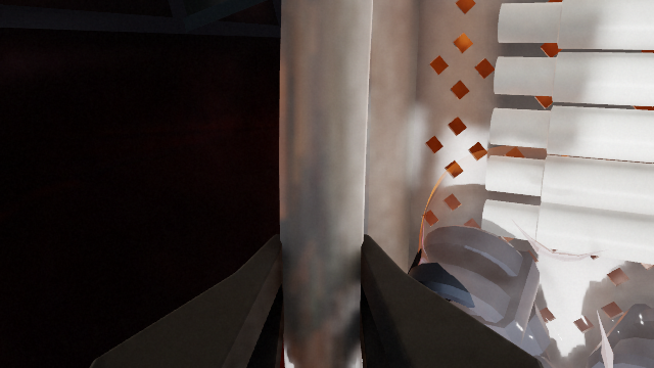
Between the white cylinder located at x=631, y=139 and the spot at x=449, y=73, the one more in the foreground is the white cylinder located at x=631, y=139.
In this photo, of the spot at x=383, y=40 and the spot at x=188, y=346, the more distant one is the spot at x=383, y=40.
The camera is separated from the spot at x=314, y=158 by 121 millimetres.
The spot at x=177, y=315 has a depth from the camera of 89 millimetres.
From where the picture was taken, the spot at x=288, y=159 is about 125 millimetres away.
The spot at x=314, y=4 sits 115 millimetres from the camera.
